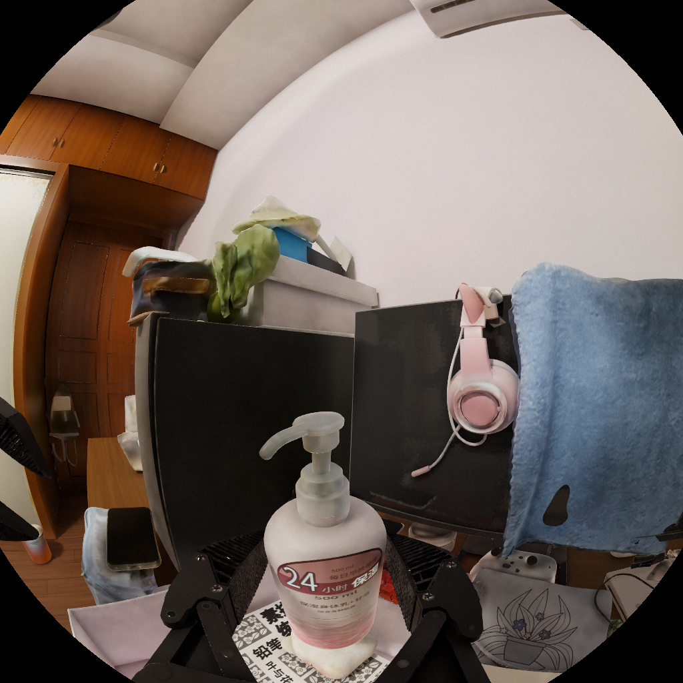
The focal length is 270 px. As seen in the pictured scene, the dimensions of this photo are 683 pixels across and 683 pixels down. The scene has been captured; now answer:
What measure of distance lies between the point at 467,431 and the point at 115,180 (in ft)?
6.535

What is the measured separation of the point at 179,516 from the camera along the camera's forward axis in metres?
0.249

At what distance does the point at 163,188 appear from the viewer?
1.260 m

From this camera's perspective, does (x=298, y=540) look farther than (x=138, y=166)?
No

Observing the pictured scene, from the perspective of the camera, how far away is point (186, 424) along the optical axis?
10.96 inches

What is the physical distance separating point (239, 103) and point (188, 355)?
1.693 metres

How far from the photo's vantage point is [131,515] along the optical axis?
280mm

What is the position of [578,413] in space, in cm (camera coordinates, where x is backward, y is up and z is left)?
(-23.1, -8.4, -27.9)

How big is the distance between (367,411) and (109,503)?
2.047ft

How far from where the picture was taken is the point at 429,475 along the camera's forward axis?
13.81 inches

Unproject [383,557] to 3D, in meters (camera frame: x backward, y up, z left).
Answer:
(-0.113, -0.114, -0.022)

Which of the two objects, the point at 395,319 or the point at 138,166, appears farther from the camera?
the point at 138,166

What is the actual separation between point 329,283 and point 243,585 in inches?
17.50

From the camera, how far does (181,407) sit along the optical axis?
27.6cm

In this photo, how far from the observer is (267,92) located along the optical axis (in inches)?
41.75

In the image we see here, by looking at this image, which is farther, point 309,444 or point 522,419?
point 522,419

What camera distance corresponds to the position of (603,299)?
0.206m

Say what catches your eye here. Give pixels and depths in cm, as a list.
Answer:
- white pink pump bottle (344,591): 9.3 cm
- phone (131,549): 20.9 cm
- pink headset (487,401): 26.4 cm
- blue towel (588,341): 22.1 cm
